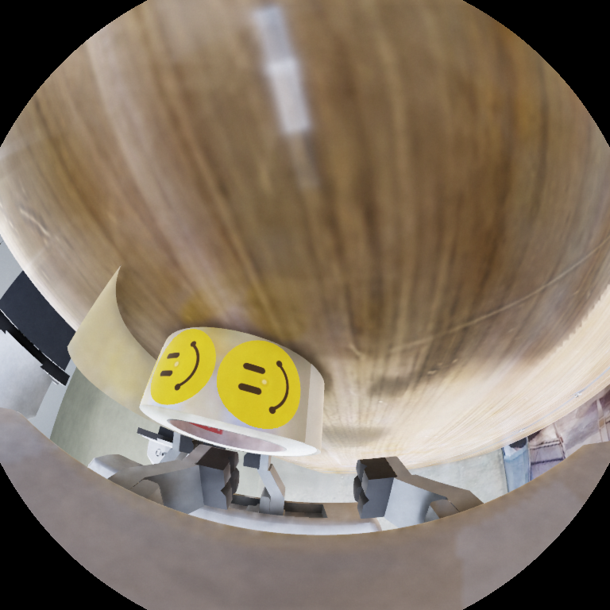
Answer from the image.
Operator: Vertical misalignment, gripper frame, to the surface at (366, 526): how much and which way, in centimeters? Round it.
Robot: down: 6 centimeters
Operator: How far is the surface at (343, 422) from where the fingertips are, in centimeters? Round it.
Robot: about 7 centimeters
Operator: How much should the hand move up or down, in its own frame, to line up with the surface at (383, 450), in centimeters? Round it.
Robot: down: 9 centimeters
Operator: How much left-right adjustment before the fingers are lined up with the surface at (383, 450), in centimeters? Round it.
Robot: right: 9 centimeters
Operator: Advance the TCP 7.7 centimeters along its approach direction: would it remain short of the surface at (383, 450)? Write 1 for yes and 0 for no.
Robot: 1
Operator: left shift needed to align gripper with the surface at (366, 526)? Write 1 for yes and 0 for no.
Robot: 0
